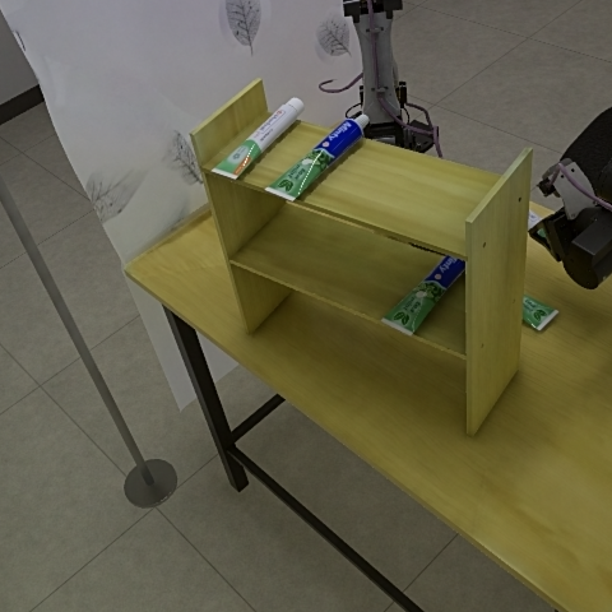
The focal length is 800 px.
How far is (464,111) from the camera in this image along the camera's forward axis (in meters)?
3.054

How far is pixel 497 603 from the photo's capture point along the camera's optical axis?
5.727 feet

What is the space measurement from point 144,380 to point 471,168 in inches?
60.41

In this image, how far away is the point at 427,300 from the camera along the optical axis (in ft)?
3.529

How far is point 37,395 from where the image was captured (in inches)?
92.53

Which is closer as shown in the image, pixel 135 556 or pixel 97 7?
pixel 97 7

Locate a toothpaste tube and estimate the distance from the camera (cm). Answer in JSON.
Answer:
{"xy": [349, 135], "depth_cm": 105.8}

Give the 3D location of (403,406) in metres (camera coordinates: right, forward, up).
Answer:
(0.145, 1.203, -0.149)

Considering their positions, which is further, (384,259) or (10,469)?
(10,469)

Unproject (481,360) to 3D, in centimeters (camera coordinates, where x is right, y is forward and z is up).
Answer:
(22.8, 105.7, -7.1)

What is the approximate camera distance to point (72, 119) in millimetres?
1314

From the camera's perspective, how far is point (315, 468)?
6.707 ft

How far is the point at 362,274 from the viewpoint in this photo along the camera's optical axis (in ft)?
3.799

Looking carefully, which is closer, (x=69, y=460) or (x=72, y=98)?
(x=72, y=98)

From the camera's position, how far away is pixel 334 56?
1.699 meters

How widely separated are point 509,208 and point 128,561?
1.398 metres

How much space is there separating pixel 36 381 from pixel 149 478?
0.575 m

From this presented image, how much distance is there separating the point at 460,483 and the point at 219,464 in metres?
1.097
